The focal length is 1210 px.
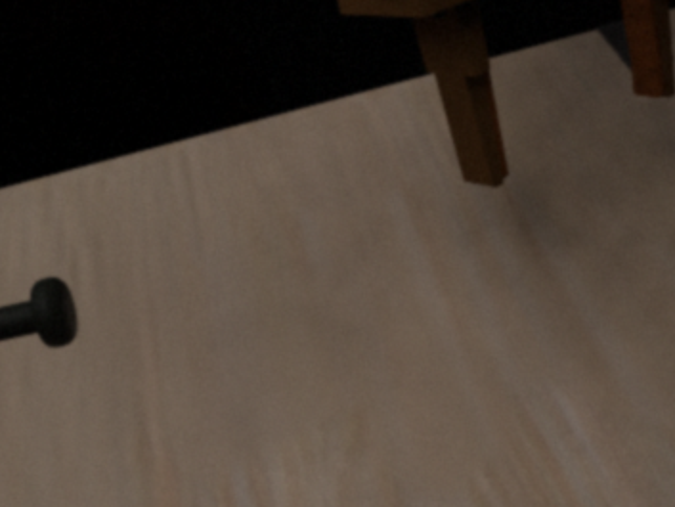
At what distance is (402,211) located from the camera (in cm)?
47.1

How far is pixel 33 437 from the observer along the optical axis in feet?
1.358

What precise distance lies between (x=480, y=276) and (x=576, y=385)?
0.213 feet

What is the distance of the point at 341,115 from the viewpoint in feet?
1.748

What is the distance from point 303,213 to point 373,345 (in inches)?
3.38

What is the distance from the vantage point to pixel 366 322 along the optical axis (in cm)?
42.6

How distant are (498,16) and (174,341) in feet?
4.297

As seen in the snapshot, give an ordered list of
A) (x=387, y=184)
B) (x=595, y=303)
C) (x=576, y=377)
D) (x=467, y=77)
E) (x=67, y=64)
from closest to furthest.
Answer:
(x=467, y=77)
(x=576, y=377)
(x=595, y=303)
(x=387, y=184)
(x=67, y=64)

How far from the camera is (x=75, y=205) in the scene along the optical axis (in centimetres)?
51.7

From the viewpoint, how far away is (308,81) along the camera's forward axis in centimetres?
161.0

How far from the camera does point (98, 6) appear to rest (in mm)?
1391

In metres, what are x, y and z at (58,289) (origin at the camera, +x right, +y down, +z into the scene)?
(-0.041, 0.005, 0.182)

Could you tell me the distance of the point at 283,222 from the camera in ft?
1.575

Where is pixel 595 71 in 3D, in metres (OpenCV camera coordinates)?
(0.113, -0.080, 0.522)

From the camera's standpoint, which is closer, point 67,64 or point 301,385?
point 301,385

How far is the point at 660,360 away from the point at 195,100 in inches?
47.66

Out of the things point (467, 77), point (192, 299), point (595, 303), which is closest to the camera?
point (467, 77)

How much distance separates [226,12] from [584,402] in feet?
3.951

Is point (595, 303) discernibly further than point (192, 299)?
No

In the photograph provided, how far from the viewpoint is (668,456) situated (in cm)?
35.4

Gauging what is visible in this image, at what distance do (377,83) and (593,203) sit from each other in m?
1.225

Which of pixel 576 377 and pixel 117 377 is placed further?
pixel 117 377

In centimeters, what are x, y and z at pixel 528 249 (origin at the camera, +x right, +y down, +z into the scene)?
(7.0, -0.1, 43.9)
